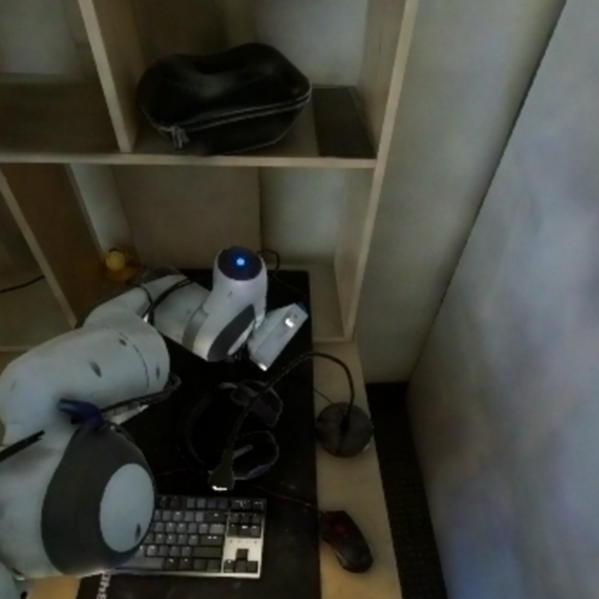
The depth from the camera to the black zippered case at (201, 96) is 70.3cm.
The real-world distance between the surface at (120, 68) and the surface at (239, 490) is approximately 72.8cm.
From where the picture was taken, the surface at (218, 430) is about 100.1cm away.
